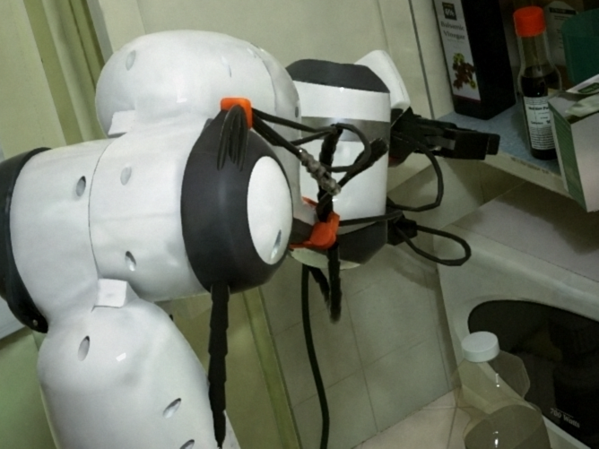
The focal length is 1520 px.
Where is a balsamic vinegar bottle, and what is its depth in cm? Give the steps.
Position in the image: (489, 90)
Opposite edges: (438, 34), (502, 21)
Span in pixels = √((502 − 438)² + (34 − 21)²) = 65 px
True span ≈ 7.7 cm
Distance = focal length × true span / span in pixels = 1520 × 7.7 / 65 = 180.1 cm
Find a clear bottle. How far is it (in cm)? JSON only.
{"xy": [495, 382], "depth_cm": 164.7}
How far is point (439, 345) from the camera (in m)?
1.936
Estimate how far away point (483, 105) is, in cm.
180.1
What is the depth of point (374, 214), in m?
1.330
